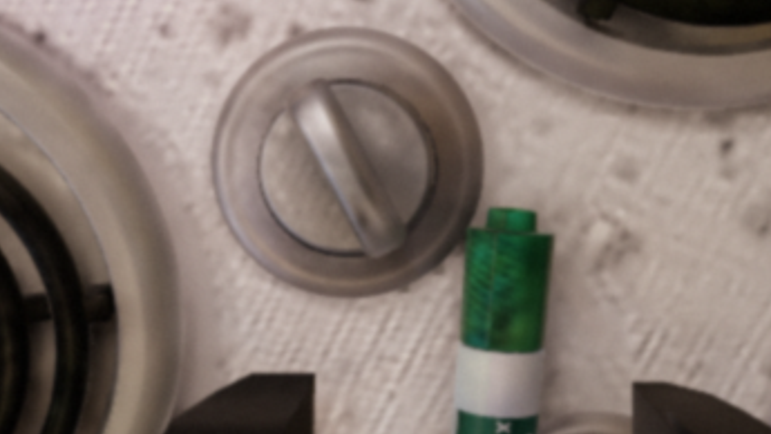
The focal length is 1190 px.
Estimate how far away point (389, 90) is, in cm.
23.0
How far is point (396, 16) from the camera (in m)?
0.234
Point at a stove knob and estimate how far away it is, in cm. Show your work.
Position in the image: (360, 162)
Edges: (268, 126), (424, 204)
Span in the image = √((424 - 268)² + (204 - 126)²) = 174 px
Real span ≈ 3.3 cm
Depth = focal length · real span / span in the image = 1190 · 3.3 / 174 = 22.6 cm
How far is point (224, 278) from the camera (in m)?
0.242
